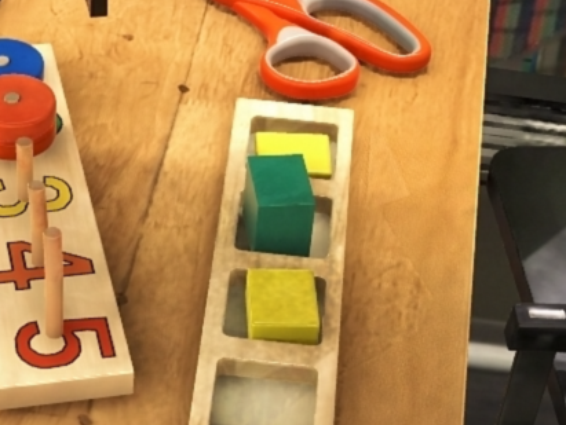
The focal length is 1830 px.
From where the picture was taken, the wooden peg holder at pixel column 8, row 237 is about 29.2 inches away.
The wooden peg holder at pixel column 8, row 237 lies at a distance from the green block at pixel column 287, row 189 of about 4.5 inches.
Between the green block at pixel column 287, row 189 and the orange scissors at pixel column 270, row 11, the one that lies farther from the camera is the orange scissors.
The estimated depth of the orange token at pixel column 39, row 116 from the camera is 30.4 inches.
